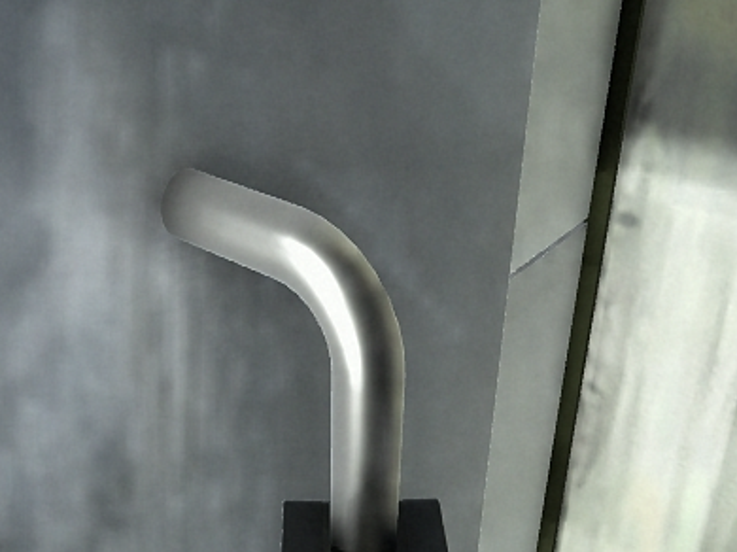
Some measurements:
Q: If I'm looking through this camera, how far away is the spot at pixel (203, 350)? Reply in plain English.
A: The spot at pixel (203, 350) appears at a camera distance of 10.8 centimeters.
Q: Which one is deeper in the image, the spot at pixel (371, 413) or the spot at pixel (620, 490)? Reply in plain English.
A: Between the spot at pixel (620, 490) and the spot at pixel (371, 413), the one lying at greater depth is the spot at pixel (620, 490).
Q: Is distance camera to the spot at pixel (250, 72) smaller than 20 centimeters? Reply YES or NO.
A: YES
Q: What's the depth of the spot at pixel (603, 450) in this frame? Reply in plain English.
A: In camera coordinates, the spot at pixel (603, 450) has a depth of 92.5 centimeters.
